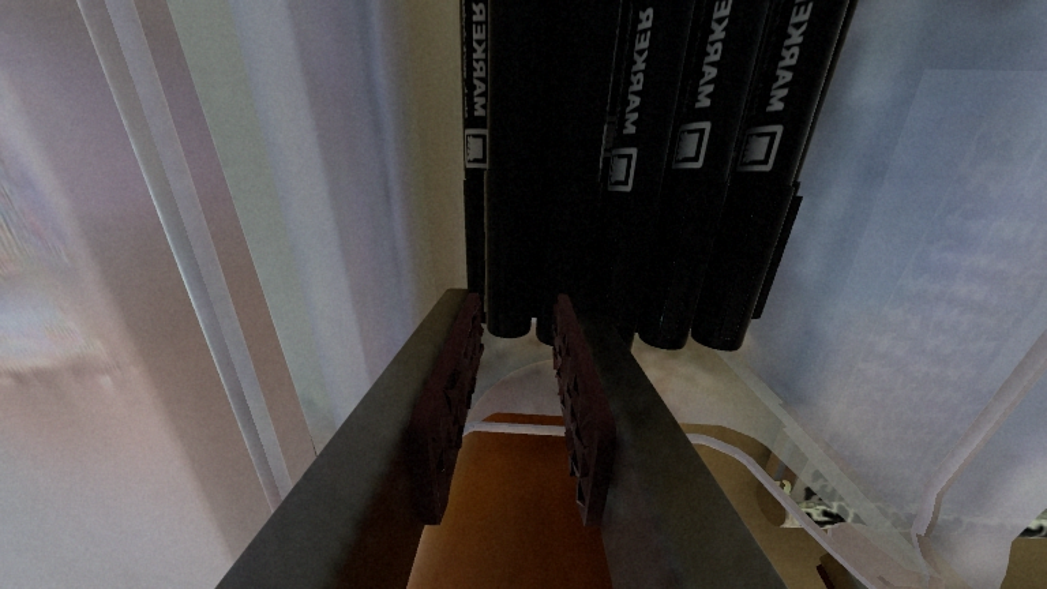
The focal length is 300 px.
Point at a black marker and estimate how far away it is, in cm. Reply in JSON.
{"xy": [573, 89], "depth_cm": 6.8}
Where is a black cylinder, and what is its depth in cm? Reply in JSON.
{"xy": [507, 225], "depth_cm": 7.8}
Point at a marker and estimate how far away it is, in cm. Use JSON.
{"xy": [788, 56], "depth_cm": 6.7}
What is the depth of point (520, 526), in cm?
6.2
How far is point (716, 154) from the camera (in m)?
0.07
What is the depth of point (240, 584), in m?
0.02
